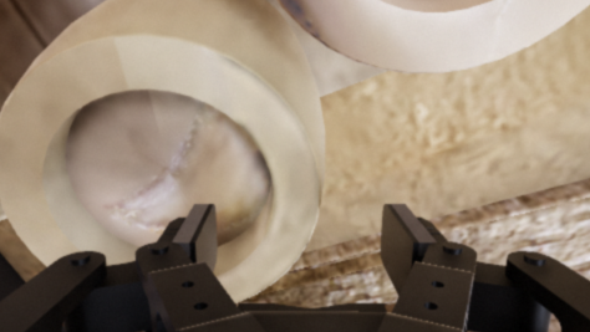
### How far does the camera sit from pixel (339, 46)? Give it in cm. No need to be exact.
Around 15 centimeters.

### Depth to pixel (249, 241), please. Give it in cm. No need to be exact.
Roughly 20 centimeters from the viewpoint.

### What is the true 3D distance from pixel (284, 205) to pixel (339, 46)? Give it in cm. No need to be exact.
I'd say 6 centimeters.

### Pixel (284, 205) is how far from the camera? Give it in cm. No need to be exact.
The depth is 18 centimeters.

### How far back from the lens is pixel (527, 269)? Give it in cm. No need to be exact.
I'd estimate 11 centimeters.

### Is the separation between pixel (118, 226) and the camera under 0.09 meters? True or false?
false

